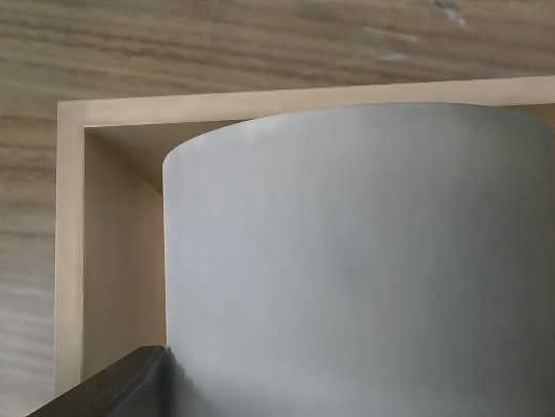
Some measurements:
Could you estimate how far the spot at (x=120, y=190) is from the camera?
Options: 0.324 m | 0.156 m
0.156 m
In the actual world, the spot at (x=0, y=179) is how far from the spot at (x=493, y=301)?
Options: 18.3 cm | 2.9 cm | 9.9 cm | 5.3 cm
18.3 cm
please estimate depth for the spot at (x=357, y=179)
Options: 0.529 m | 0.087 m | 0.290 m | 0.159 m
0.087 m
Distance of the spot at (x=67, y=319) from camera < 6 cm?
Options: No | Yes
No
